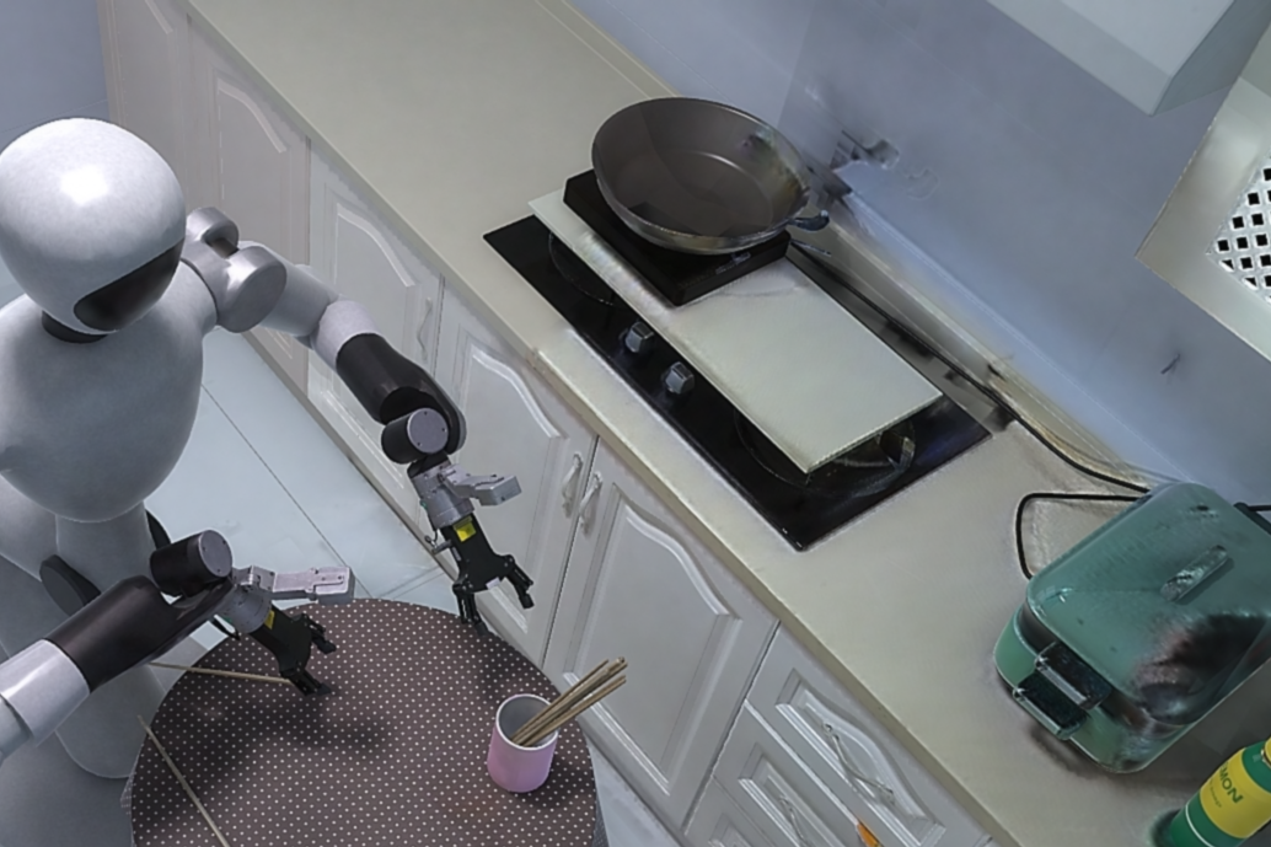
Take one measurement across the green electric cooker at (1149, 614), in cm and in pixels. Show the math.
Real size ≈ 27.2 cm
Edges: (1083, 538), (1223, 700)
Size in the image = sqrt((1223 - 1083)^2 + (700 - 538)^2) = 214 px
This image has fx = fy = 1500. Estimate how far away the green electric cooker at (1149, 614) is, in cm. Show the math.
Depth = focal length * real size / size in the image = 1500 * 27.2 / 214 = 190.7 cm
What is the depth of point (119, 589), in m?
1.681
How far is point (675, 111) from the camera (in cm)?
239.3
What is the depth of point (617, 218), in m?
2.343
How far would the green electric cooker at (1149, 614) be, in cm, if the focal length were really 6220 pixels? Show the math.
Depth = focal length * real size / size in the image = 6220 * 27.2 / 214 = 790.6 cm
